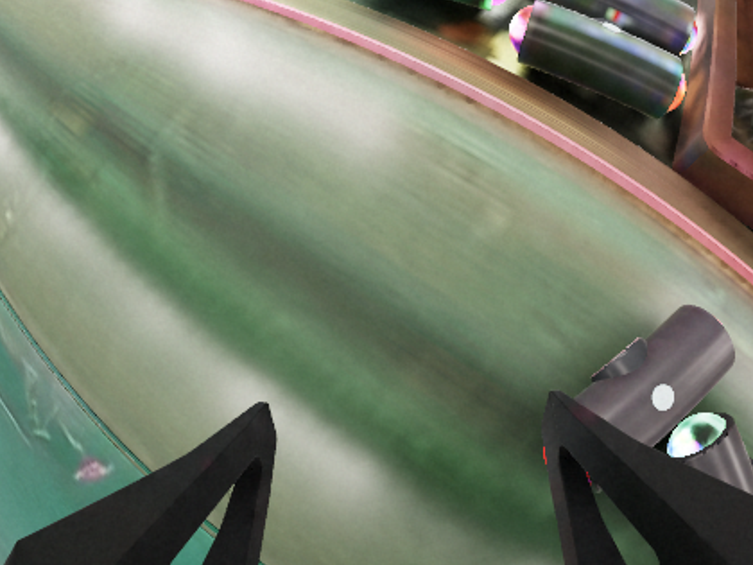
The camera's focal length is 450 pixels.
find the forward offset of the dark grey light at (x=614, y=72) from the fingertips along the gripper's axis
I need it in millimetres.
162 millimetres

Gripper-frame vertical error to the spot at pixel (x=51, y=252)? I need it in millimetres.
11 millimetres down

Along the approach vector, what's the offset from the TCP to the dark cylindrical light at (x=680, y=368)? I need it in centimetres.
5.1 centimetres

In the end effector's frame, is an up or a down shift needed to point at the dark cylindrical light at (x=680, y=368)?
down

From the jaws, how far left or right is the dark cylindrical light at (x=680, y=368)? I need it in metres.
0.125 metres right

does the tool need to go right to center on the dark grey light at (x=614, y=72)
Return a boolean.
true

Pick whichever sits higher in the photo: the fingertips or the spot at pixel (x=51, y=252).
the spot at pixel (x=51, y=252)

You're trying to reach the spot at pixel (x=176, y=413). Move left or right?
left

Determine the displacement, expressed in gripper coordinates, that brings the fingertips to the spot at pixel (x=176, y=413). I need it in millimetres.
125 millimetres left / 82 millimetres down / 76 millimetres forward

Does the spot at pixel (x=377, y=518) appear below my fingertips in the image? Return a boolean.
true

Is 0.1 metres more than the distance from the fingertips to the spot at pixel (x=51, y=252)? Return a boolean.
false

